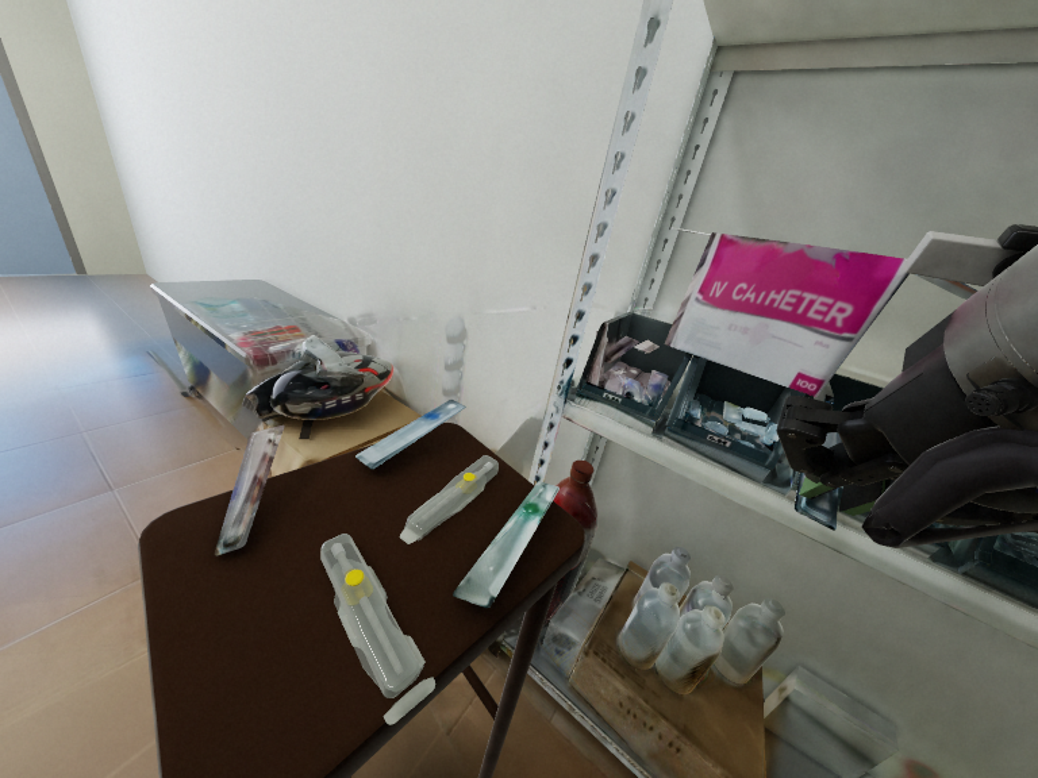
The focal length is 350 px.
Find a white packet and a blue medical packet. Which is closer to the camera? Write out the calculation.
White packet: at (361, 592), depth ≈ 24.1 cm
Blue medical packet: at (437, 418), depth ≈ 41.4 cm
Compare the depths: 24.1 < 41.4
Closer: white packet
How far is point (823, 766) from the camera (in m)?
0.732
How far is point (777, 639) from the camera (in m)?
0.639
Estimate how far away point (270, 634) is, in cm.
22.0
